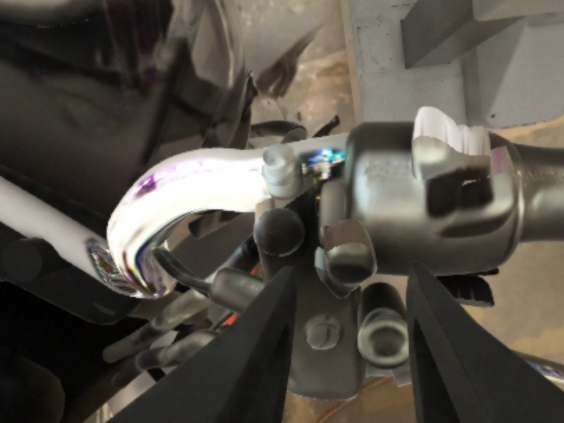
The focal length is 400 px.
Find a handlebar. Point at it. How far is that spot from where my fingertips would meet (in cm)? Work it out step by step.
Where the fingertips would meet: pixel (351, 281), depth ≈ 11.3 cm
Handlebar: pixel (341, 240), depth ≈ 10.7 cm
Ahead = object depth - fingertip depth = 10.7 - 11.3 = -0.6 cm
Right of the fingertips ≈ -0.3 cm
Down from the fingertips ≈ -1.2 cm
Distance = √(ahead² + right² + down²) = √((-0.6)² + (-0.3)² + (-1.2)²) = 1.4 cm
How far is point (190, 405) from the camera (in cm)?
5.7
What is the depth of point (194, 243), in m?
0.771
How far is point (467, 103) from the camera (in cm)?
104.5
